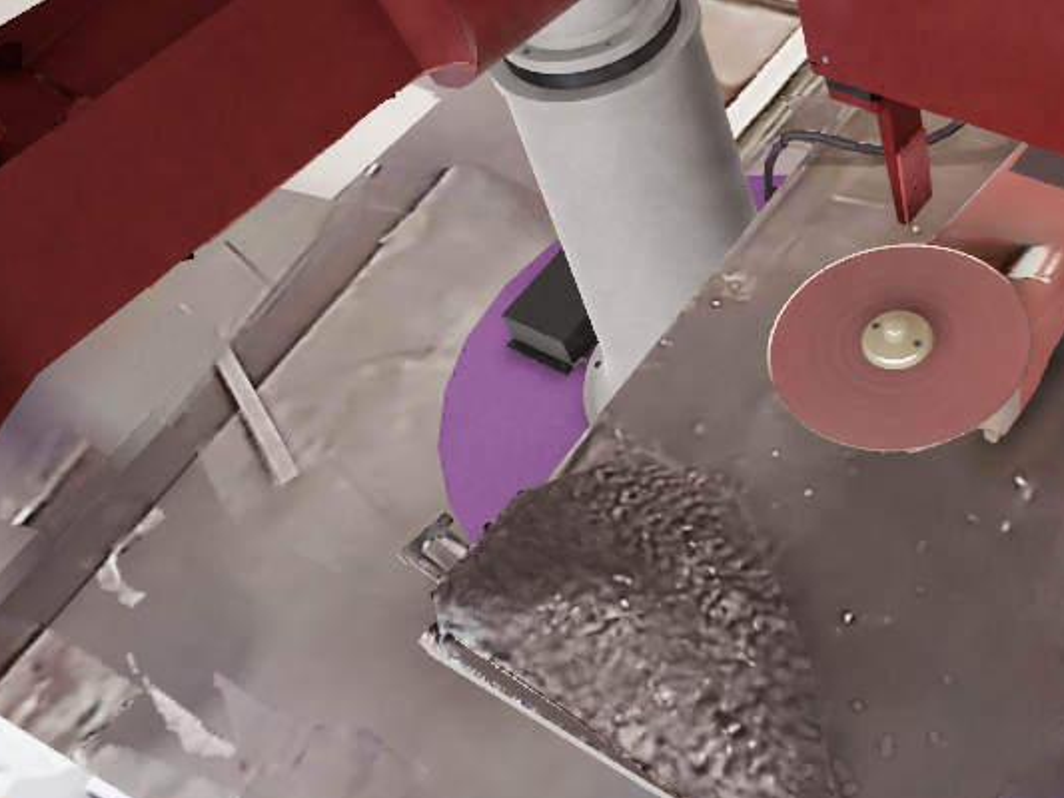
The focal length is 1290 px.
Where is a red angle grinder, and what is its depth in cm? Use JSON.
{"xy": [883, 366], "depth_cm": 51.9}
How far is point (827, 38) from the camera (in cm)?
52.8
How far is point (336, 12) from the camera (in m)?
0.231
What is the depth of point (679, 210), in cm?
98.9
